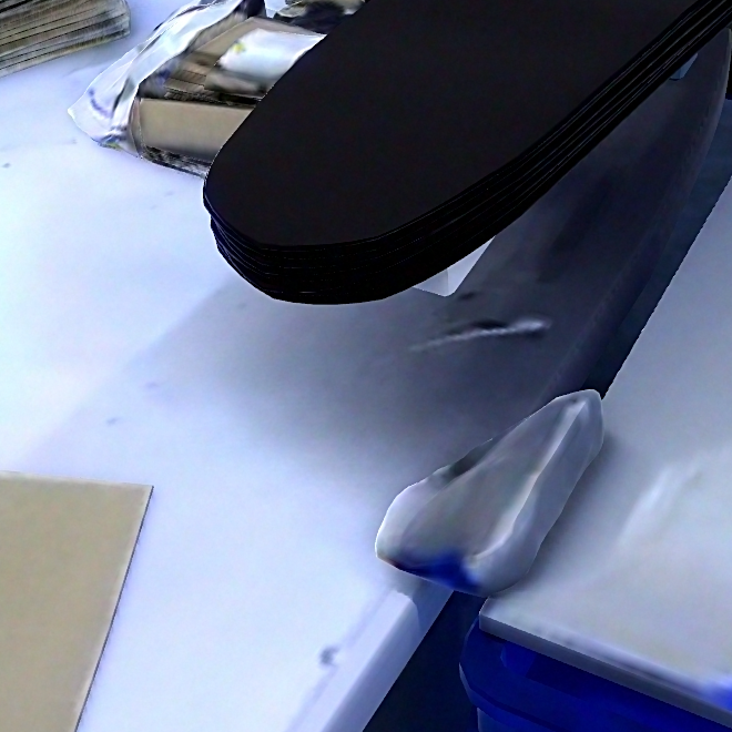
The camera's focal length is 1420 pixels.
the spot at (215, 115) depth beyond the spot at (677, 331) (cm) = 15.5
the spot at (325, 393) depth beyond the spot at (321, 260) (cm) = 15.5
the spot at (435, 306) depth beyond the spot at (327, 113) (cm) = 13.2
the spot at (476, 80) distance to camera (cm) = 77.1
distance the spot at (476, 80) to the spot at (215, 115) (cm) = 26.5
